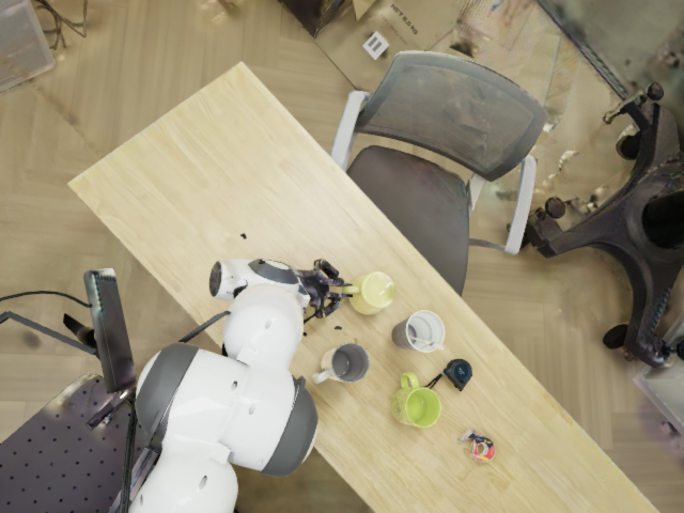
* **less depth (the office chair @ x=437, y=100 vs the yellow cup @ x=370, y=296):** the yellow cup
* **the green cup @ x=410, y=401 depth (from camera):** 1.29 m
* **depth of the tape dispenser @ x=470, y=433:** 1.31 m
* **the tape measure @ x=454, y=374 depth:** 1.31 m
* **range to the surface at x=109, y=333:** 0.76 m
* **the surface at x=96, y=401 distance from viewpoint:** 1.05 m
